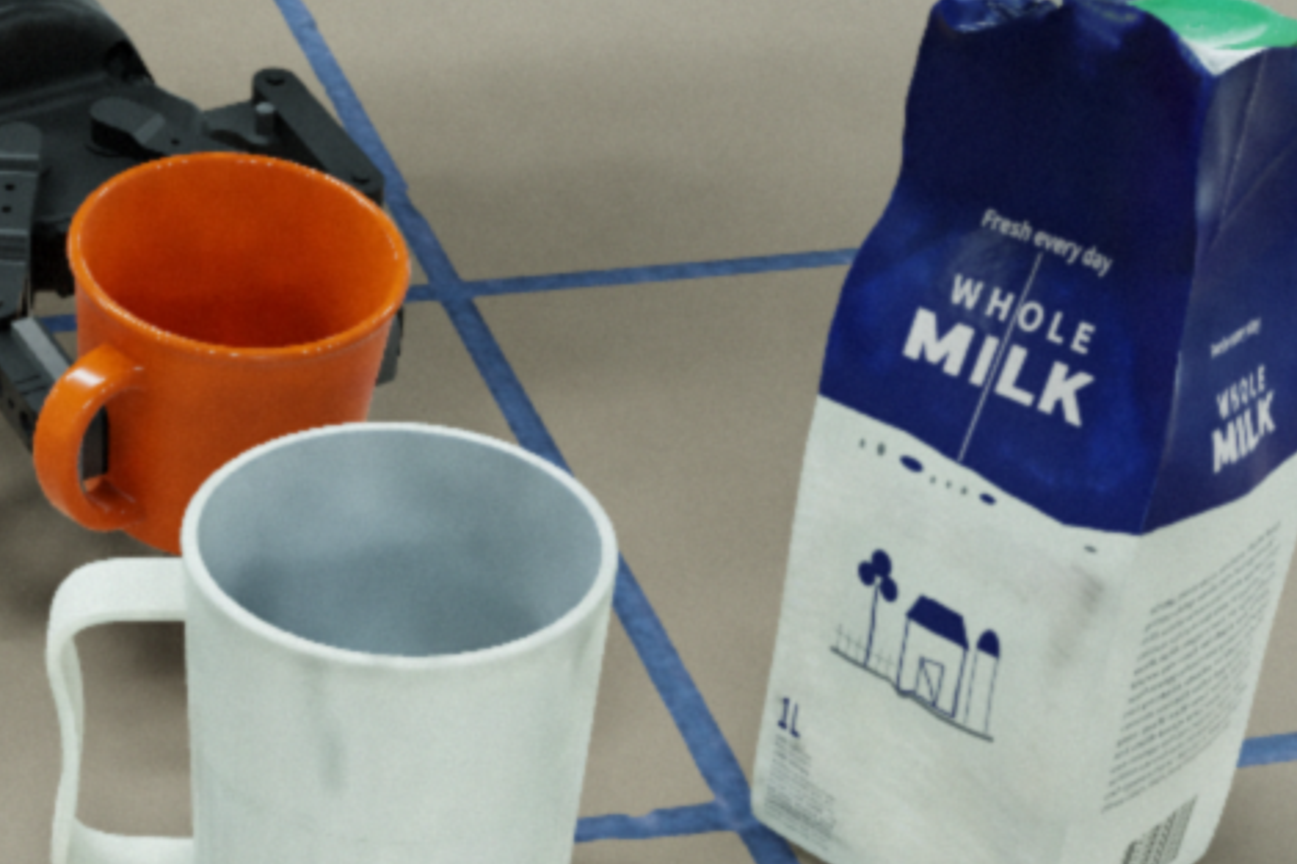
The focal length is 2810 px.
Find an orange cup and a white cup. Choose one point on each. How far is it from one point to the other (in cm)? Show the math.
Orange cup: at (169, 266), depth ≈ 66.7 cm
White cup: at (365, 641), depth ≈ 59.2 cm
Difference in the image plane ≈ 9.6 cm
Depth difference = 66.7 - 59.2 = 7.5 cm
Total distance = √(difference in the image plane² + depth difference²) = √(9.6² + 7.5²) = 12.2 cm
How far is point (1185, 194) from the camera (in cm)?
48.8
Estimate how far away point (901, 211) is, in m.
0.537
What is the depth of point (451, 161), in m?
0.887
